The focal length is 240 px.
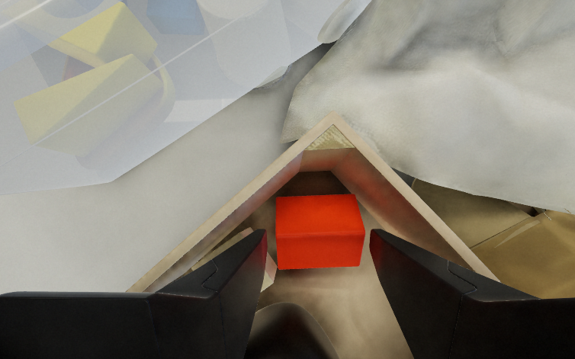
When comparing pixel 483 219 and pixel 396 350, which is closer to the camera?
pixel 483 219

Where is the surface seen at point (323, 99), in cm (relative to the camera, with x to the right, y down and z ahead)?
(1.9, -4.2, 12.3)

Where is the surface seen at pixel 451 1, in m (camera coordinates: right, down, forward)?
(0.063, -0.068, 0.091)

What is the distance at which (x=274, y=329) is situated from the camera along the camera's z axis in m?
0.100

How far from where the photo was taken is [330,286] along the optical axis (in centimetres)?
13.7

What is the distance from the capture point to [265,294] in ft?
0.451

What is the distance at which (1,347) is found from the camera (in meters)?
0.037

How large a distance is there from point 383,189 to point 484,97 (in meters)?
0.048

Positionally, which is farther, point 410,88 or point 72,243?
point 72,243

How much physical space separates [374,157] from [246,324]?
72 mm

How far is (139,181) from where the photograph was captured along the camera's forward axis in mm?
150

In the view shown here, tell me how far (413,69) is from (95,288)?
21.2 centimetres

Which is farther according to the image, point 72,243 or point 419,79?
point 72,243

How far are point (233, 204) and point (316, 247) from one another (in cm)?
4.6

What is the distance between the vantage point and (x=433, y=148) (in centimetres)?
9.2

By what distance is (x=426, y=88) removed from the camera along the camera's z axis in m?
0.093

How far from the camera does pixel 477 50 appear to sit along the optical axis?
0.328ft
